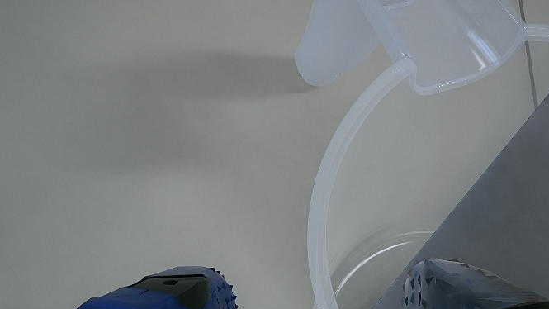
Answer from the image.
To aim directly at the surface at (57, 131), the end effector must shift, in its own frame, down.
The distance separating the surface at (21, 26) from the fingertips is 15.7 cm.
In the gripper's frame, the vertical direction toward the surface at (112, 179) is down.
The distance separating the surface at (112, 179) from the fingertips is 11.1 cm.
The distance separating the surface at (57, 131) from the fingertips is 12.7 cm.
